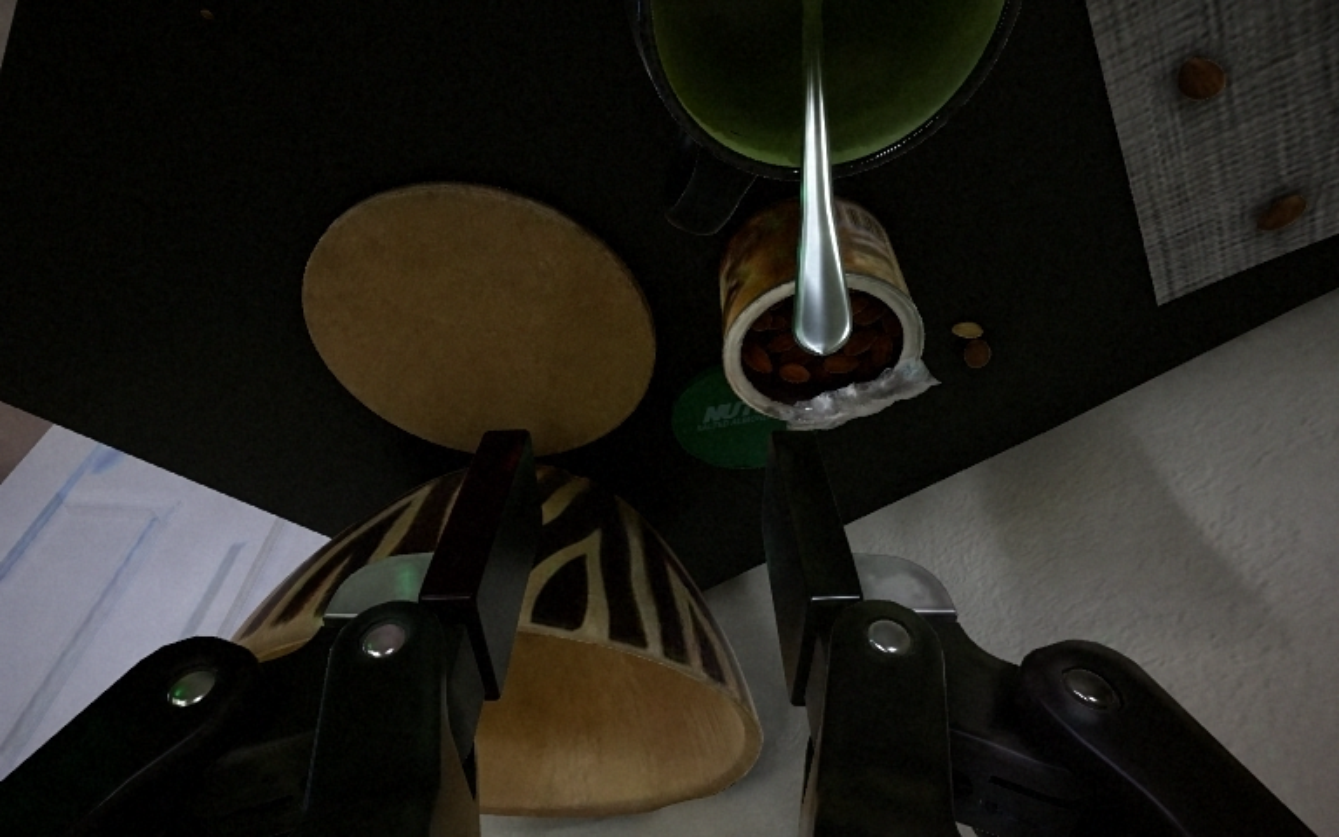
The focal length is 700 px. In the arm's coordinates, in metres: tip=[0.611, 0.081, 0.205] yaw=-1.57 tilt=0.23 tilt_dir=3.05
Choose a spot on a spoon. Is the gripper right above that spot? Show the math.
Spoon: pixel (820, 251)
Spot straight below the gripper: (671, 34)
Offset right in the picture ~ 0.041 m
Offset up in the picture ~ -0.009 m
Picture right, in the arm's axes = (cos(yaw), sin(yaw)) = (cos(-1.57), sin(-1.57)) = (0.001, -1.000)
Picture up, in the arm's axes = (-sin(yaw), cos(yaw)) = (1.000, 0.001)
Move = offset right * picture right + offset up * picture up = 0.041 * (0.001, -1.000) + (-0.009) * (1.000, 0.001) = (-0.009, -0.041) m
Target = tip + move = (0.611, 0.081) + (-0.009, -0.041) = (0.602, 0.040) m
Distance to move = sqrt((-0.009)**2 + (-0.041)**2) = 0.042 m
Lined up (within 0.02 m)? 0.042 >= 0.02, so no
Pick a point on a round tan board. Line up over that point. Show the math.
Round tan board: pixel (553, 321)
Spot straight below the gripper: (671, 34)
Offset right in the picture ~ -0.060 m
Offset up in the picture ~ -0.134 m
Picture right, in the arm's axes = (cos(yaw), sin(yaw)) = (cos(-1.57), sin(-1.57)) = (0.001, -1.000)
Picture up, in the arm's axes = (-sin(yaw), cos(yaw)) = (1.000, 0.001)
Move = offset right * picture right + offset up * picture up = -0.060 * (0.001, -1.000) + (-0.134) * (1.000, 0.001) = (-0.134, 0.060) m
Target = tip + move = (0.611, 0.081) + (-0.134, 0.060) = (0.477, 0.141) m
Distance to move = sqrt((-0.134)**2 + 0.060**2) = 0.147 m
Lined up before moving (within 0.02 m)? 0.147 >= 0.02, so no
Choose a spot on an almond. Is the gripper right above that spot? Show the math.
Almond: pixel (1277, 220)
Spot straight below the gripper: (671, 34)
Offset right in the picture ~ 0.267 m
Offset up in the picture ~ -0.070 m
Picture right, in the arm's axes = (cos(yaw), sin(yaw)) = (cos(-1.57), sin(-1.57)) = (0.001, -1.000)
Picture up, in the arm's axes = (-sin(yaw), cos(yaw)) = (1.000, 0.001)
Move = offset right * picture right + offset up * picture up = 0.267 * (0.001, -1.000) + (-0.070) * (1.000, 0.001) = (-0.070, -0.267) m
Target = tip + move = (0.611, 0.081) + (-0.070, -0.267) = (0.541, -0.186) m
Distance to move = sqrt((-0.070)**2 + (-0.267)**2) = 0.276 m
Lined up (within 0.02 m)? 0.276 >= 0.02, so no
